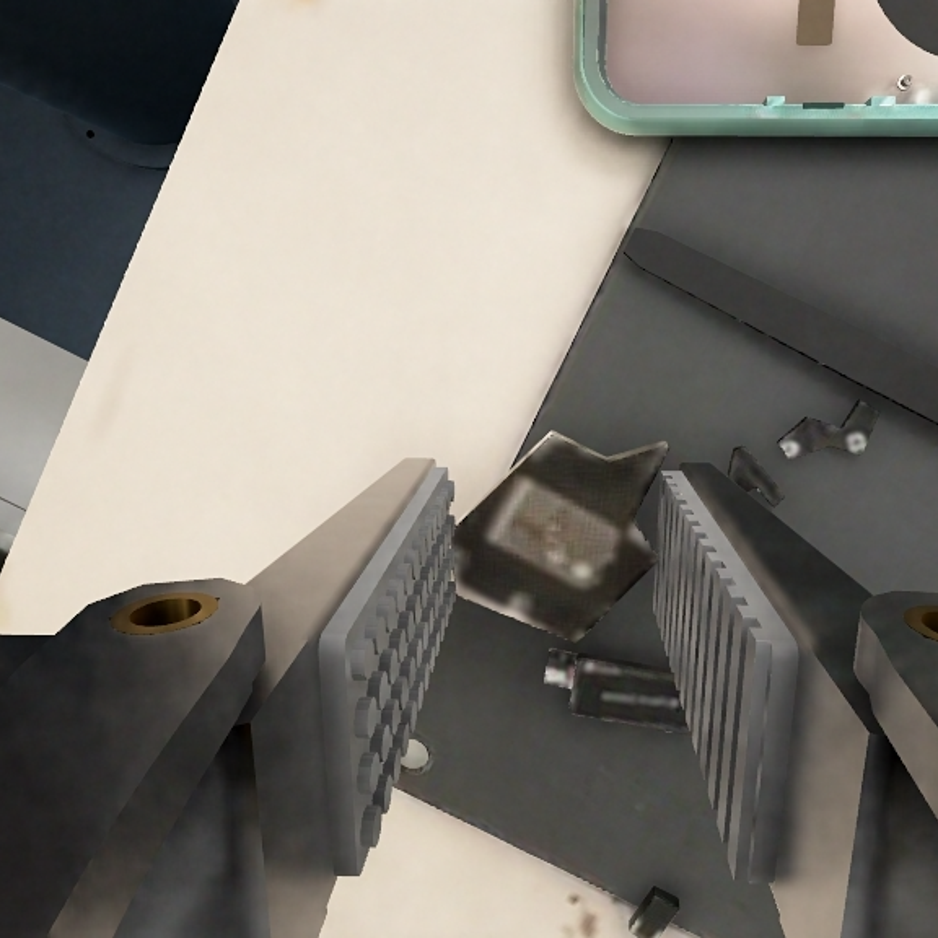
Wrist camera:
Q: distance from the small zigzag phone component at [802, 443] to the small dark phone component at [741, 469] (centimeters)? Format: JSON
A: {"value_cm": 1.2}
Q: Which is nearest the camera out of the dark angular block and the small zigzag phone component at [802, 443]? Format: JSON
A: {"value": "dark angular block"}
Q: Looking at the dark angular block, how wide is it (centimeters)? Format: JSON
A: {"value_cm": 2.9}
